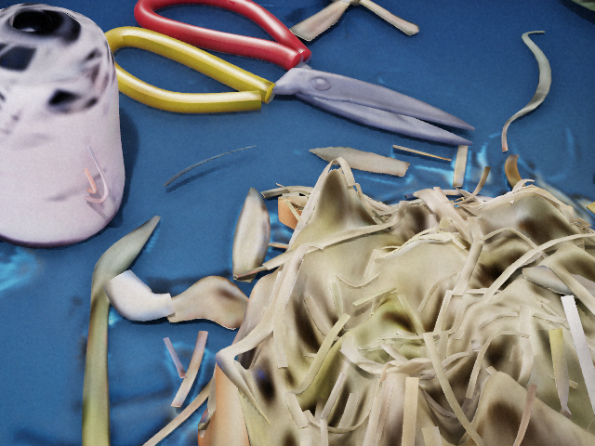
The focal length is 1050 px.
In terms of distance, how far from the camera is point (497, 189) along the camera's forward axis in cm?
54.4

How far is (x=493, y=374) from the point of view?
35.7cm

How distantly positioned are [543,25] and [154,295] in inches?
13.29

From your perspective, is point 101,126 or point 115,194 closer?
point 101,126

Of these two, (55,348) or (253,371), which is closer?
(253,371)

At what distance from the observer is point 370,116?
56.8cm

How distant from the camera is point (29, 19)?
0.447 metres

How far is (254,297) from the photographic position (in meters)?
0.450

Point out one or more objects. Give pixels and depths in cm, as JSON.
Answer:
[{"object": "green husk leaf", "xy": [94, 400], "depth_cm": 41.9}, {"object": "thin pale husk scrap", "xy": [544, 78], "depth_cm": 61.4}, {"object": "husk shred", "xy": [250, 255], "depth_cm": 48.7}]

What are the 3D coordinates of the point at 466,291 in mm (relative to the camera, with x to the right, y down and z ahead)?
(69, 28, 429)

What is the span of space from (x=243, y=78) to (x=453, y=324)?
0.707 ft

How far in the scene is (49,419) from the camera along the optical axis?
0.416 meters

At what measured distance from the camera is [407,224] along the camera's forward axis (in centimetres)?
48.1

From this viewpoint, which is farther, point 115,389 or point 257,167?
point 257,167

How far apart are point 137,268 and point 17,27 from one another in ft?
0.389

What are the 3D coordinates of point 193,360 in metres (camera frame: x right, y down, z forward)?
(-0.043, 0.057, 0.435)

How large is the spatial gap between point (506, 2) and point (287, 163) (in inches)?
8.92

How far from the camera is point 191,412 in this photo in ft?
1.379
